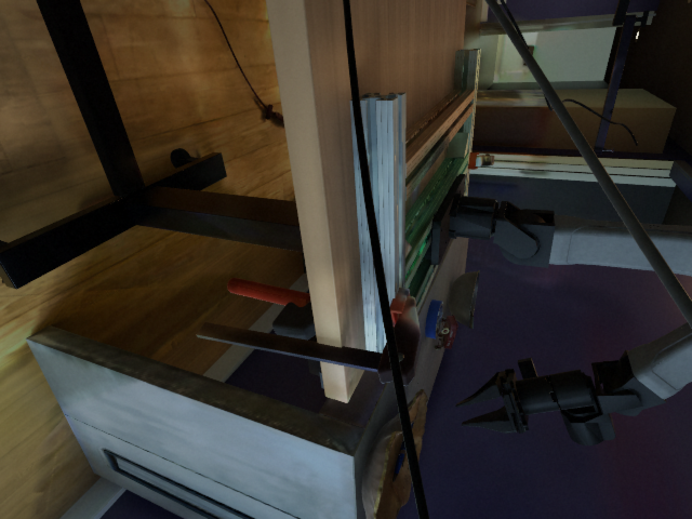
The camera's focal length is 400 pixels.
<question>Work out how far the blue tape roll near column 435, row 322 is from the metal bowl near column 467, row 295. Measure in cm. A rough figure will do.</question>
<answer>It comes to 34 centimeters.</answer>
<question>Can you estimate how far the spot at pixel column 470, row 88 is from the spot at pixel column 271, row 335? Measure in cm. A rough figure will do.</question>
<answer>Straight line: 57 centimeters.</answer>
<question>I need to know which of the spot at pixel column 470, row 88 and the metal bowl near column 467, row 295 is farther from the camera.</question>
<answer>the metal bowl near column 467, row 295</answer>
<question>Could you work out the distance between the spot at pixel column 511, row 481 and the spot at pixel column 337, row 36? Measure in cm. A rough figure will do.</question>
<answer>Just about 110 centimeters.</answer>
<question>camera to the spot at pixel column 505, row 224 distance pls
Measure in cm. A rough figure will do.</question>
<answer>Close to 54 centimeters.</answer>
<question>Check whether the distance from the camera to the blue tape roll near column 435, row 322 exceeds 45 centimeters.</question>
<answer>yes</answer>
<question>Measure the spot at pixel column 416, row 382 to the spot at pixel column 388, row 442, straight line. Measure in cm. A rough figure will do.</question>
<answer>Around 39 centimeters, point to point.</answer>
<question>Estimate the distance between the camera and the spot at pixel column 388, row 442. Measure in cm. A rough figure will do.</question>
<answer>58 centimeters.</answer>
